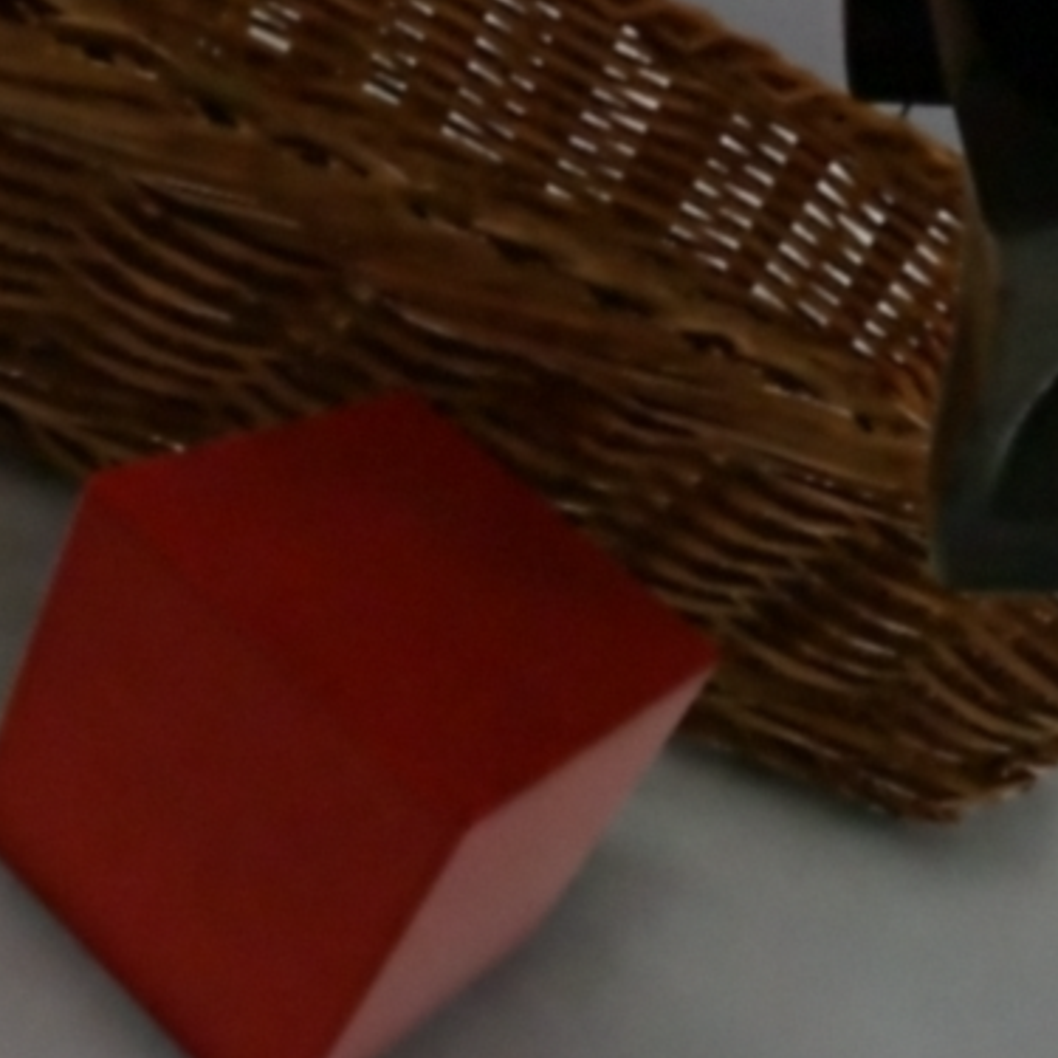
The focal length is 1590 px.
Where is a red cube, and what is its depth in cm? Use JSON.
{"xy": [306, 695], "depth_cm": 13.8}
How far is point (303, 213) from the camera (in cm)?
17.2
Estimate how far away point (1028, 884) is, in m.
0.26
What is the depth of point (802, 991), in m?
0.21
